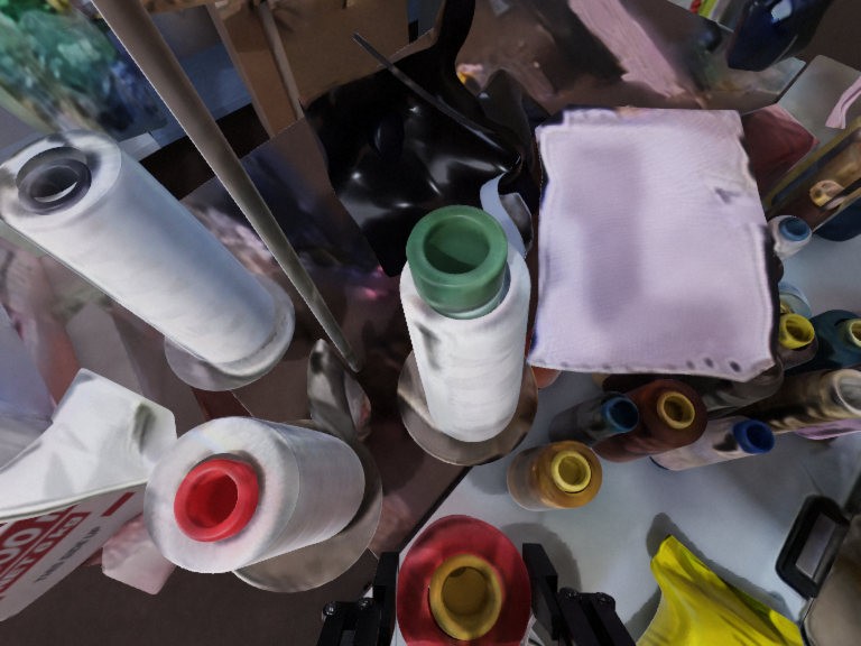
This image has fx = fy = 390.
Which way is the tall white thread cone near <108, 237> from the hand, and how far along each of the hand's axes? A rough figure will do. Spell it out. sixteen centimetres to the left / thirteen centimetres up / three centimetres forward
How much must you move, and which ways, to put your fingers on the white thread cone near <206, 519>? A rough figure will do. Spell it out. ten centimetres to the left / two centimetres up / one centimetre forward
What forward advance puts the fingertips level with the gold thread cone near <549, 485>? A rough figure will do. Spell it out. nine centimetres
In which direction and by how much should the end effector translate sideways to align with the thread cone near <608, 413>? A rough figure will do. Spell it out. ten centimetres to the right
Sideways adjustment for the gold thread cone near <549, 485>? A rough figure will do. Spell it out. six centimetres to the right
